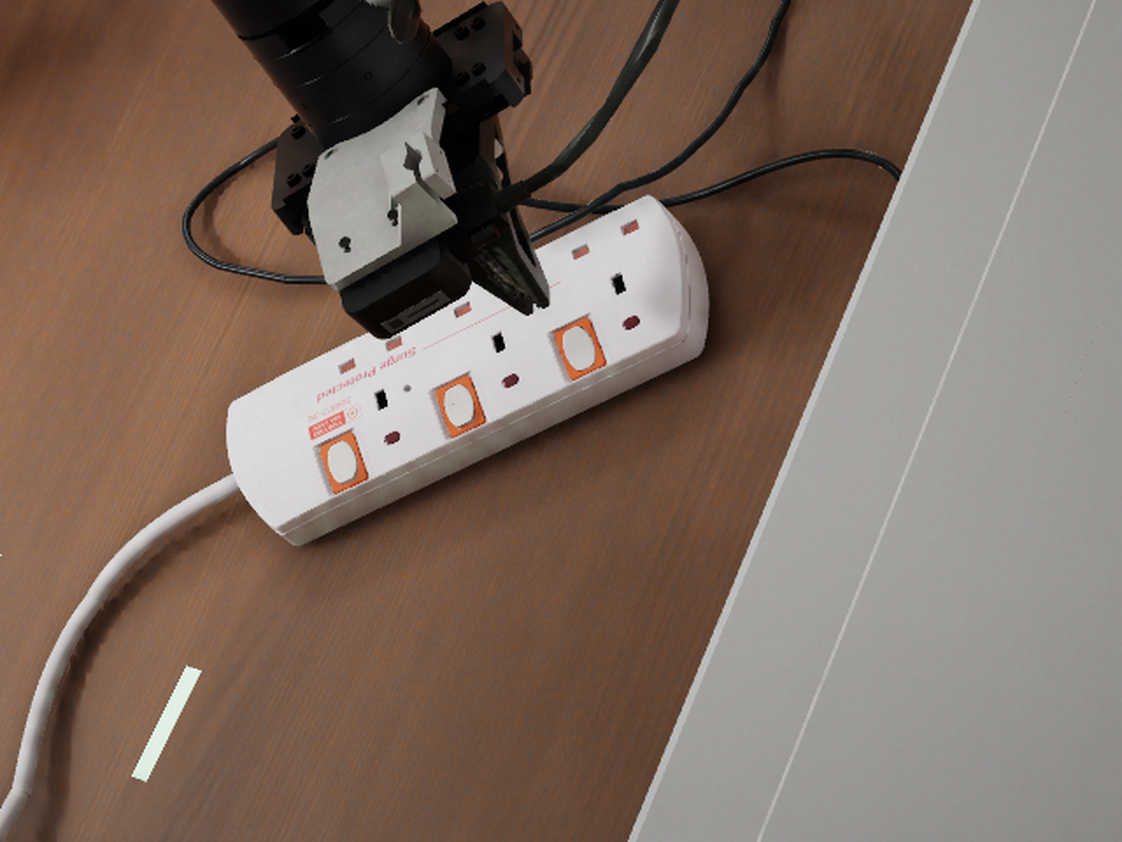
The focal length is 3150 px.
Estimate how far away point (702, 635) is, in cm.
118.5
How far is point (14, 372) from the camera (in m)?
1.394
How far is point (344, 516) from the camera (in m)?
1.272
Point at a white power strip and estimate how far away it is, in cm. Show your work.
Position in the image: (532, 379)
Edges: (240, 489), (701, 261)
Span in pixels = √((701 - 240)² + (489 - 261)²) = 514 px
True span ≈ 21.1 cm
Depth = focal length × true span / span in pixels = 3150 × 21.1 / 514 = 129.3 cm
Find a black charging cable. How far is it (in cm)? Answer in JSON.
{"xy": [596, 207], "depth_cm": 124.5}
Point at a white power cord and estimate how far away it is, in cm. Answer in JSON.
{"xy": [56, 665], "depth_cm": 130.3}
